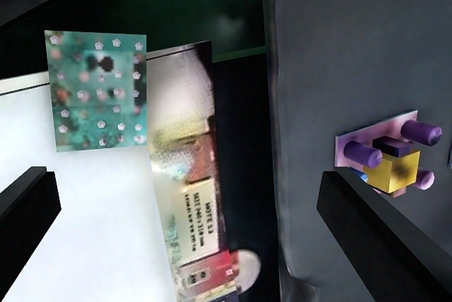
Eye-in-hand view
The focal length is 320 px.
<question>which direction should the robot hand go, and how much, to face the circuit board at pixel column 90, row 80 straight on
Round it.</question>
<answer>4 centimeters to the left; 2 centimeters up</answer>
<question>Which is nearer the gripper, the surface at column 432, row 0 or the surface at column 116, row 99?</question>
<answer>the surface at column 116, row 99</answer>
<question>How far does the surface at column 220, row 150 sit to either side of the jaws? Round it.</question>
<answer>2 centimeters to the right</answer>
<question>3 centimeters forward along the gripper axis — would that still leave it short of the circuit board at pixel column 90, row 80?</question>
<answer>yes</answer>
<question>The surface at column 220, row 150 — how far ahead of the fingertips along the approach axis? Round it.</question>
<answer>12 centimeters</answer>
